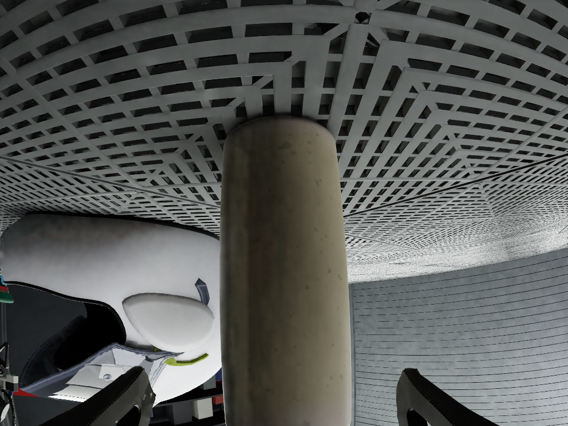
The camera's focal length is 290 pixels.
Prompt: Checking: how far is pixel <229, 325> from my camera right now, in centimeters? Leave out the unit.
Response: 11.1

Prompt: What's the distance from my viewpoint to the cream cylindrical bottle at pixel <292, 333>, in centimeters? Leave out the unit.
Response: 10.1

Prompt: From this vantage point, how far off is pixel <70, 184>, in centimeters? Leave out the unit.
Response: 19.2

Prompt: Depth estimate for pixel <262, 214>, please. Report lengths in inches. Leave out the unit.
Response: 4.5

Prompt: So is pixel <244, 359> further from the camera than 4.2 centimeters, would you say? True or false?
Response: true

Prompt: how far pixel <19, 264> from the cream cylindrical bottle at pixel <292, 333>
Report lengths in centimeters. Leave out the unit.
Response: 28.8

